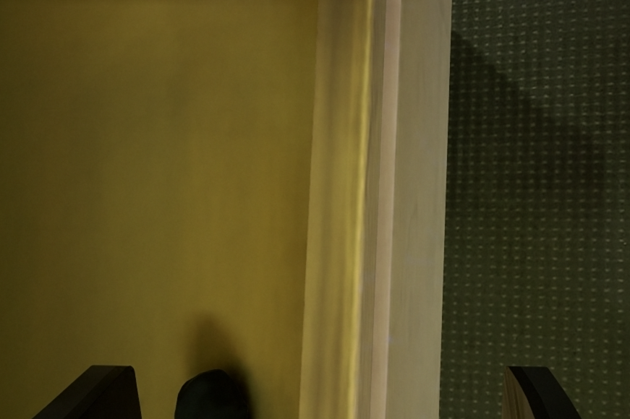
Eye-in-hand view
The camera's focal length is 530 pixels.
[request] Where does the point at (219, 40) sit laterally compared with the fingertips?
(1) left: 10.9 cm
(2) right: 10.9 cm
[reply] (1)
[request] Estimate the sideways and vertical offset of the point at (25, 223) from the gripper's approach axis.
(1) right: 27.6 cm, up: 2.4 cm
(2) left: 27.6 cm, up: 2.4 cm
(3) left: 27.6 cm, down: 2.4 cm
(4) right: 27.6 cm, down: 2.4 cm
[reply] (3)
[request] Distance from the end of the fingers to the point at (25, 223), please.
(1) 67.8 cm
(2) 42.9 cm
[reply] (2)
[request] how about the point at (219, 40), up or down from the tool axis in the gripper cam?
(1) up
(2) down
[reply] (1)
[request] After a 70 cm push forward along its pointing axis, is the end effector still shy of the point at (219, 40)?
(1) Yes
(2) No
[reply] (2)
